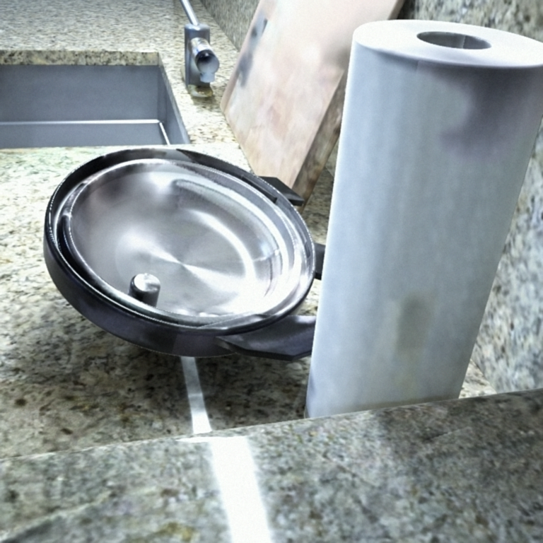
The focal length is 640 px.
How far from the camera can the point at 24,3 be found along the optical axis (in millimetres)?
1761

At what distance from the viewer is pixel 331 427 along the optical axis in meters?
0.33

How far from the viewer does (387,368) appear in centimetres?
39.7

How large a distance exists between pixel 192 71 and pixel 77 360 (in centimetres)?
76.0

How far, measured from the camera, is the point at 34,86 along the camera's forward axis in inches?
55.71

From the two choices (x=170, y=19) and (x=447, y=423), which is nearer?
(x=447, y=423)

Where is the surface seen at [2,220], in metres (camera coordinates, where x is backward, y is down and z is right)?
(-0.724, -0.057, -0.303)

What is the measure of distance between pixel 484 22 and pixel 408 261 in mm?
267

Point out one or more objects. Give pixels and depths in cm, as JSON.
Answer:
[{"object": "paper towel roll", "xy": [402, 343], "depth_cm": 38.6}]

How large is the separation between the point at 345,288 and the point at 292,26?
0.59m

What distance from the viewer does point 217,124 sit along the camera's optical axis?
104.0 centimetres

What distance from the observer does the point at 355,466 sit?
308 millimetres

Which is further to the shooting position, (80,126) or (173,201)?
(80,126)

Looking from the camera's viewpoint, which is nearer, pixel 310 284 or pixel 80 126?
pixel 310 284

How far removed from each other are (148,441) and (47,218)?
25.3cm

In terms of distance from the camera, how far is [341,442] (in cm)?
32.0

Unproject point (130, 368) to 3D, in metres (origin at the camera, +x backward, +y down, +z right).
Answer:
(-0.529, 0.080, -0.116)

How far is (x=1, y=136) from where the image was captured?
54.36 inches
